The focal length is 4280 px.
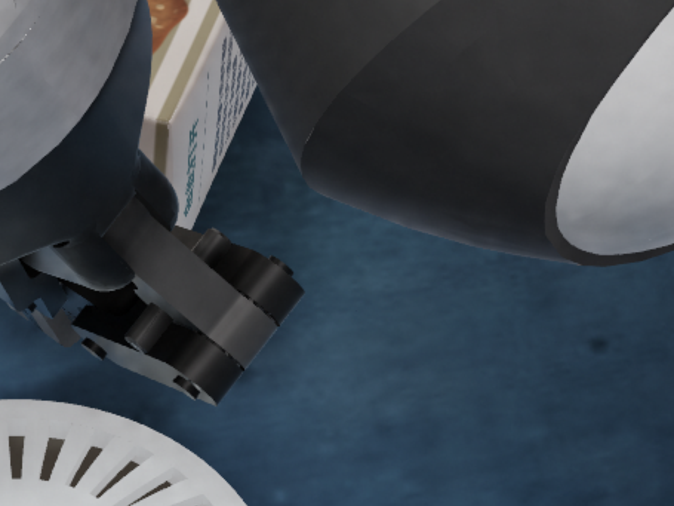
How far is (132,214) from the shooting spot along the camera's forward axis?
0.70 metres

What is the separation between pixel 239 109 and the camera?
863mm

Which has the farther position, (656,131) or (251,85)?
(251,85)

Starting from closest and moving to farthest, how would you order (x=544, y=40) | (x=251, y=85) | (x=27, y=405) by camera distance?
(x=544, y=40)
(x=27, y=405)
(x=251, y=85)

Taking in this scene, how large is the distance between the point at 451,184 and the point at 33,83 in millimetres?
118

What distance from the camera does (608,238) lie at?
519mm

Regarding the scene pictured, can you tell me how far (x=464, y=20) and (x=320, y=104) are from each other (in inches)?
1.02

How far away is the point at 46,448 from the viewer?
0.78 m

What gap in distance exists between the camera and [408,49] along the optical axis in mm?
491

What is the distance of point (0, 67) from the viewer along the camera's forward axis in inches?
23.56

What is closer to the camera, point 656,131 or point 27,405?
point 656,131

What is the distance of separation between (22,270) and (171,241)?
38 mm

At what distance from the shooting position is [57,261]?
701 mm

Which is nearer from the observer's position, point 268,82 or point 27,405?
point 268,82

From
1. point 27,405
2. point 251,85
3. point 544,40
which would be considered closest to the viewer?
point 544,40

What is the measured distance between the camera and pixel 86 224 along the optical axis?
2.244ft

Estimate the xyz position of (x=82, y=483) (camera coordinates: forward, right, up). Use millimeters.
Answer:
(761, -45, -41)

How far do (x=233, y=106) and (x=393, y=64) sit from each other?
0.36m

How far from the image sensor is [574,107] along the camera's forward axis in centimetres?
49.4

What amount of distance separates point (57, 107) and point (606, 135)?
145mm

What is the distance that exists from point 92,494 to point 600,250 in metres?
0.25

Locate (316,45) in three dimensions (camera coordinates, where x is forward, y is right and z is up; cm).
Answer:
(50.2, -0.2, 2.4)

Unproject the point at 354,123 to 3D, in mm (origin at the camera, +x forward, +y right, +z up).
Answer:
(504, 2, 15)
